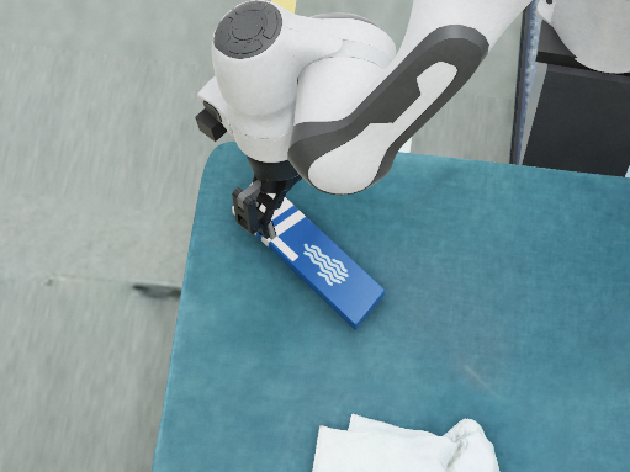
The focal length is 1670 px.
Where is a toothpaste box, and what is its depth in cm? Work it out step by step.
Position in the image: (333, 263)
Endpoints: (304, 280), (337, 245)
Apparent span = √((337 - 304)² + (280 - 245)²) = 48 px
Real span ≈ 5.7 cm
Depth = focal length · real span / apparent span = 1670 · 5.7 / 48 = 198.3 cm
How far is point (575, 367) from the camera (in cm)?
190.0
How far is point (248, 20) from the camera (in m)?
1.617
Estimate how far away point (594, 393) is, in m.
1.888
